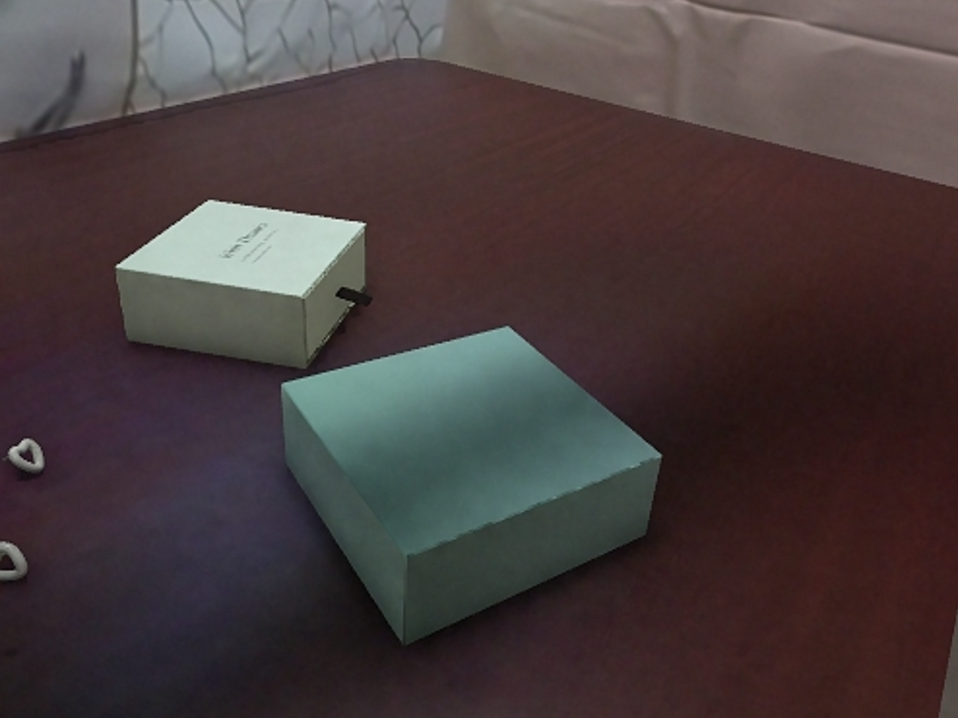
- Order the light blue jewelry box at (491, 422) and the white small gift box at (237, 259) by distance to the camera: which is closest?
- The light blue jewelry box is the nearer one.
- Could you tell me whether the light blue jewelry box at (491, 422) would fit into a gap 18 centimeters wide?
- yes
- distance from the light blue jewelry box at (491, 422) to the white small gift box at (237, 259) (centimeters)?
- Close to 15.4 centimeters.
